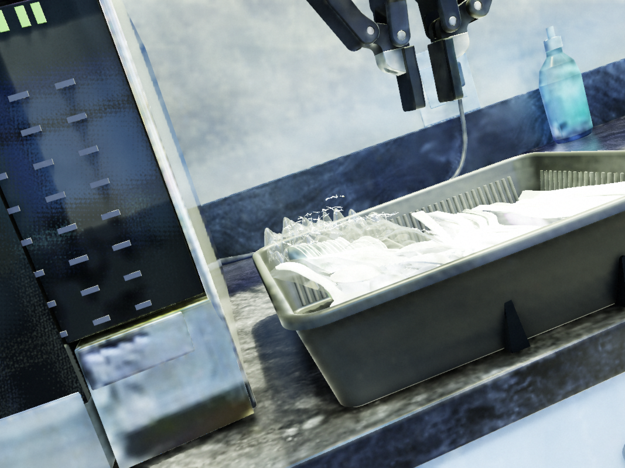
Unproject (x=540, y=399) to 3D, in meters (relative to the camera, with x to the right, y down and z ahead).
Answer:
(0.137, 0.099, 0.321)

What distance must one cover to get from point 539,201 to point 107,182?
0.367 m

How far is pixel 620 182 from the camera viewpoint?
417 mm

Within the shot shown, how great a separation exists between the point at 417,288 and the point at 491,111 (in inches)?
29.69

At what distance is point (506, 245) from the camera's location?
305mm

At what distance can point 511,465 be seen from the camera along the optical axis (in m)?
0.335

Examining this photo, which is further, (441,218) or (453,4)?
(441,218)

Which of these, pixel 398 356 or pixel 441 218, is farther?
pixel 441 218

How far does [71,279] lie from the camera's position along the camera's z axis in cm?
31.1

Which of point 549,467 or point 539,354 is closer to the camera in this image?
point 539,354

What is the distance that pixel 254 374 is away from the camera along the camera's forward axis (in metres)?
0.417

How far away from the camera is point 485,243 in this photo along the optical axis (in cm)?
41.9

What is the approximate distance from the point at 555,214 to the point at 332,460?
241mm

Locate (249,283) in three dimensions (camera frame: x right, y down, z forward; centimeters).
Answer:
(-8.2, 6.5, 69.4)

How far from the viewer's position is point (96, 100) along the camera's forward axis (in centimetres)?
30.4

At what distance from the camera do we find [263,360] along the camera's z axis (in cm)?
43.9

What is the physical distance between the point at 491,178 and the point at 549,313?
0.245 metres

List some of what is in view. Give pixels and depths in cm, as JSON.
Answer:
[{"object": "fork", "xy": [440, 231], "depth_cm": 45.1}, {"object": "white spoon", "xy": [309, 272], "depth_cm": 38.5}, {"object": "soap bottle", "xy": [571, 96], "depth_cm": 91.9}]
